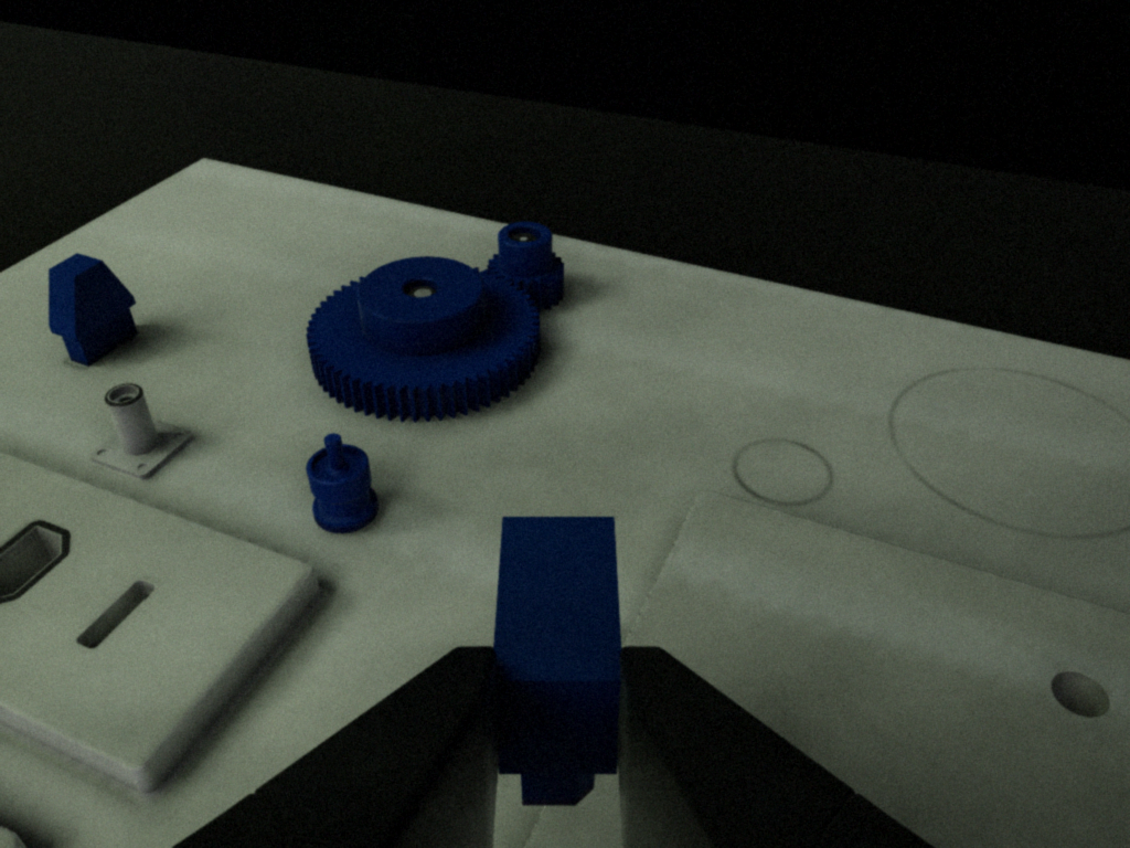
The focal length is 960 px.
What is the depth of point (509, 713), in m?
0.091
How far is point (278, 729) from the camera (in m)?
0.173
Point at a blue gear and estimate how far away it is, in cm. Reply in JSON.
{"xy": [532, 267], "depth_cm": 27.4}
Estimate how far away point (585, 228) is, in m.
0.334
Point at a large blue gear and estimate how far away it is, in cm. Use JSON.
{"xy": [483, 332], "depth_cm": 25.4}
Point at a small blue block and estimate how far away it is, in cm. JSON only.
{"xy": [99, 326], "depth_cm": 25.6}
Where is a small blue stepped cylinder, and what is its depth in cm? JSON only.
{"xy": [350, 480], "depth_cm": 20.3}
